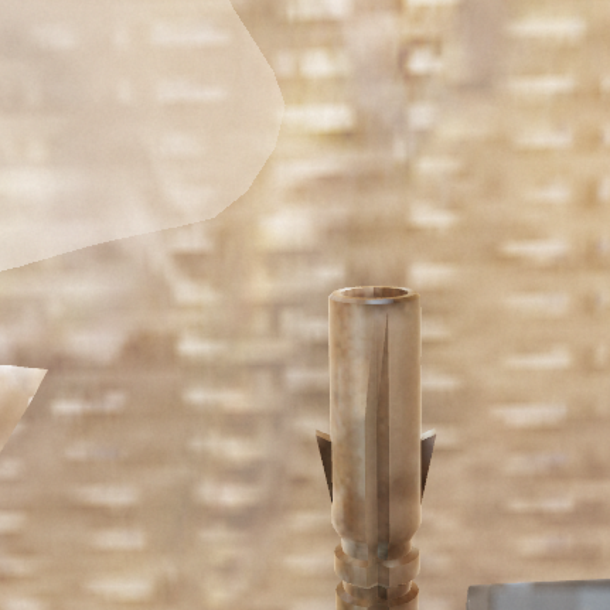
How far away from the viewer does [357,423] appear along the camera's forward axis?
4.43 inches

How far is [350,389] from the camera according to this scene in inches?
4.43

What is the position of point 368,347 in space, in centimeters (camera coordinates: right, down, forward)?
(0.7, 0.4, 11.1)

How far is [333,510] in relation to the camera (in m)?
0.12

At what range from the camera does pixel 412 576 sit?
0.384ft

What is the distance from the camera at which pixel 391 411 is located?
112 mm

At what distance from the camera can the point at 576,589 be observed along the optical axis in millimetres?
66

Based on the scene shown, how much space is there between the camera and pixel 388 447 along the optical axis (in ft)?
0.37

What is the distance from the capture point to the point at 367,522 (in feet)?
0.38

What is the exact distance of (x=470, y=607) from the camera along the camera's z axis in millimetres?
106
